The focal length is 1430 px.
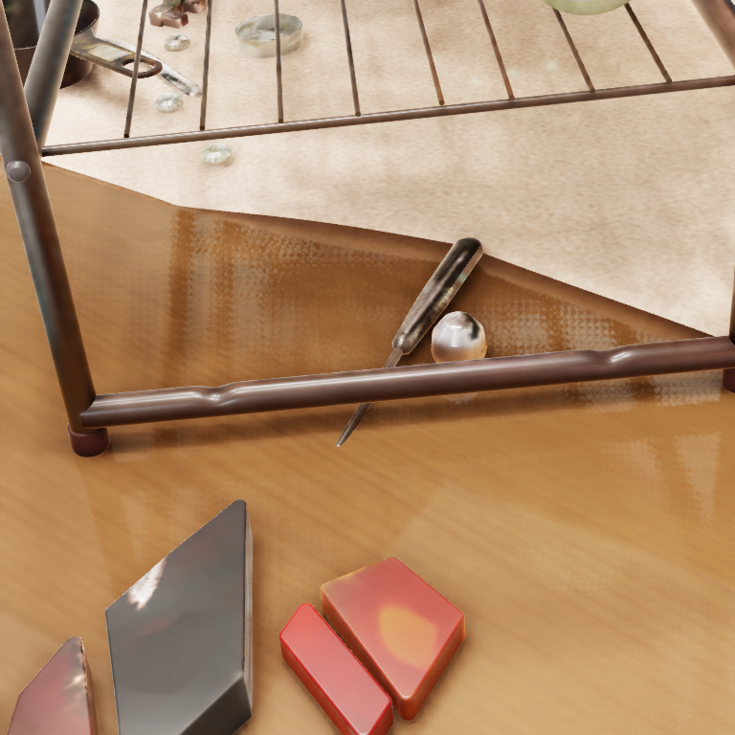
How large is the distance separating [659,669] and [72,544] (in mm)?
237

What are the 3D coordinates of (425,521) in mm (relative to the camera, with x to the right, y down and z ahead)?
(23, 62, 573)

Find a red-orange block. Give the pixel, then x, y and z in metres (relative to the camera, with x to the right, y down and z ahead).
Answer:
(407, 656), at (0.014, 0.101, 0.500)

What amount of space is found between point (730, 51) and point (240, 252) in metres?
0.284

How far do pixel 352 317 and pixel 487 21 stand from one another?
16.0 cm

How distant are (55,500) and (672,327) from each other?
0.953 feet

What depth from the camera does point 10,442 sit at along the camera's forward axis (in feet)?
2.082

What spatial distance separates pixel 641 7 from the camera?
37.59 inches

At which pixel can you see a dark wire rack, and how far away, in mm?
(133, 408), 608 mm

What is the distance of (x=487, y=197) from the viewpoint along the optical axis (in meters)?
0.761

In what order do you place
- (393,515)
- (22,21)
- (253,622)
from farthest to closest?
(22,21) → (393,515) → (253,622)

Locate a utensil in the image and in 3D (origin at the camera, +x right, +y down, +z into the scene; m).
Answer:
(411,327), at (0.020, -0.018, 0.663)

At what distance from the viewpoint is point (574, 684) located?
50.0 centimetres

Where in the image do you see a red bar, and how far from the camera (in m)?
(337, 672), 0.496 m

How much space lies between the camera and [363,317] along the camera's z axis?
2.270 ft

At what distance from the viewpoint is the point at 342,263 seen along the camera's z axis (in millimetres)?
732

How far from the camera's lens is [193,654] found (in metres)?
0.495

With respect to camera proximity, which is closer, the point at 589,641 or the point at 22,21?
the point at 589,641

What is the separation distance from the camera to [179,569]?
531 mm

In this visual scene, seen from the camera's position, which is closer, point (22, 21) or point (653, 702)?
point (653, 702)

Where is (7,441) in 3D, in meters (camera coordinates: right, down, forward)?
(-0.160, 0.033, 0.635)
